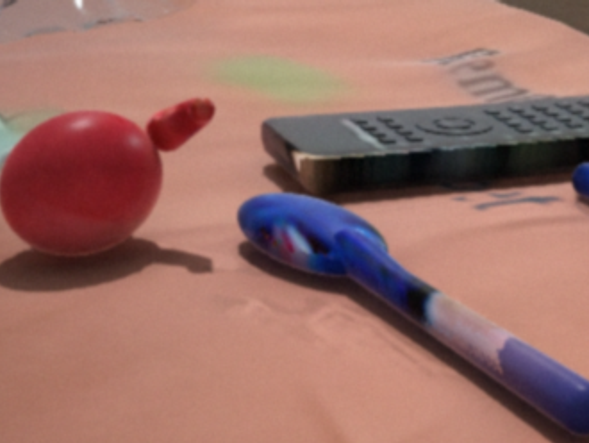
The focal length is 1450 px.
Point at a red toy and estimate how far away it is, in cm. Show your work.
Position in the image: (50, 190)
Opposite edges: (101, 111), (117, 244)
Span in the image = √((117 - 101)² + (244 - 111)²) = 134 px
Actual span ≈ 4.3 cm
Depth = focal length · actual span / span in the image = 1450 · 4.3 / 134 = 46.5 cm
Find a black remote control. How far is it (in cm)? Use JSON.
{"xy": [548, 147], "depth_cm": 58.0}
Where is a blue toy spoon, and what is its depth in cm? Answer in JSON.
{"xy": [325, 231], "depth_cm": 44.8}
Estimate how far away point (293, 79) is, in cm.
71.7
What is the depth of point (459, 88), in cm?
73.9
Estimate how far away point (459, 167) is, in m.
0.57
